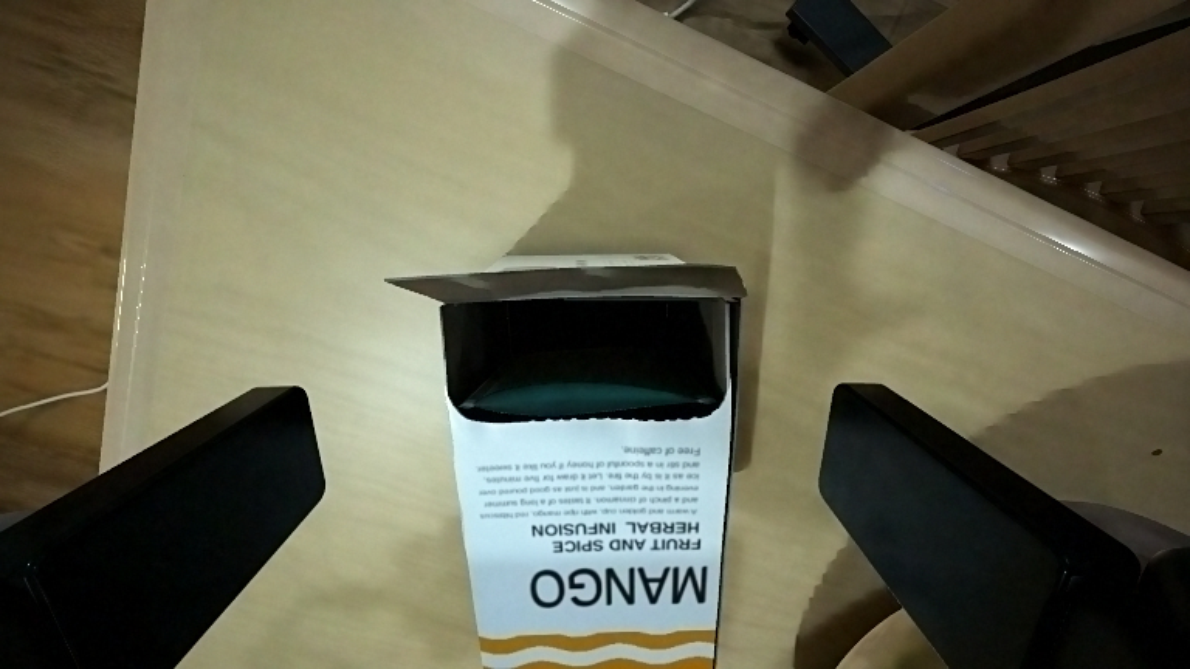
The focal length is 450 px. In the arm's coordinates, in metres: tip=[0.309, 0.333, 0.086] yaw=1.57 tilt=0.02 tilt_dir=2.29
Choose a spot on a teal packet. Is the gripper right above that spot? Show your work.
Teal packet: pixel (553, 381)
Going straight down, the gripper lands at: (581, 294)
Error right in the image ≈ -0.006 m
Error up in the image ≈ -0.005 m
Image right, in the arm's axes = (cos(yaw), sin(yaw)) = (cos(1.57), sin(1.57)) = (0.001, 1.000)
Image up, in the arm's axes = (-sin(yaw), cos(yaw)) = (-1.000, 0.001)
Move = error right * image right + error up * image up = -0.006 * (0.001, 1.000) + (-0.005) * (-1.000, 0.001) = (0.005, -0.006) m
Goal = tip + move = (0.309, 0.333) + (0.005, -0.006) = (0.314, 0.327) m
Length of the move = sqrt(0.005^2 + (-0.006)^2) = 0.008 m
Lined up (within 0.02 m)? 0.008 < 0.02, so yes
